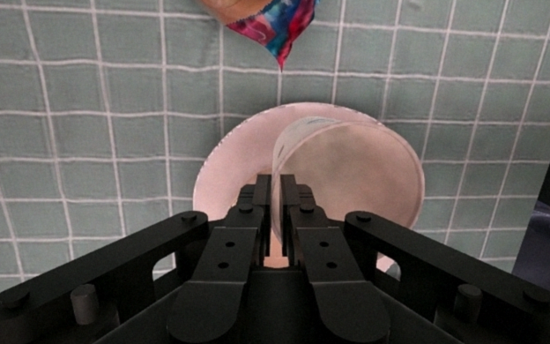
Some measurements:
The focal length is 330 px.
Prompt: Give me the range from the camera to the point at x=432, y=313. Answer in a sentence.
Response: The point at x=432, y=313 sits 0.088 m from the camera.

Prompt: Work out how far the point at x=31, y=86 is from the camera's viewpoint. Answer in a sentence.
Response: The depth of the point at x=31, y=86 is 0.258 m.

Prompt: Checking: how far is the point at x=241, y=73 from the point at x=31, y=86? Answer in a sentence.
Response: The estimated distance from the point at x=31, y=86 to the point at x=241, y=73 is 0.163 m.

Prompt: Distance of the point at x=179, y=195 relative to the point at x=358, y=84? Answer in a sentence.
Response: Between the point at x=358, y=84 and the point at x=179, y=195, the distance is 0.188 m.

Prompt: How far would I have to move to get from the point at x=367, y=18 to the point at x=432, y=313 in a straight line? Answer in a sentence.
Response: The distance of the point at x=367, y=18 from the point at x=432, y=313 is about 0.247 m.

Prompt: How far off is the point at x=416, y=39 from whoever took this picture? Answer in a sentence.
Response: The depth at the point at x=416, y=39 is 0.281 m.

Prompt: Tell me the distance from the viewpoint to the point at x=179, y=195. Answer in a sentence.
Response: The distance from the camera to the point at x=179, y=195 is 0.305 m.

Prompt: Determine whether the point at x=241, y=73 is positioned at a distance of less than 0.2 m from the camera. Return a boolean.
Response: False

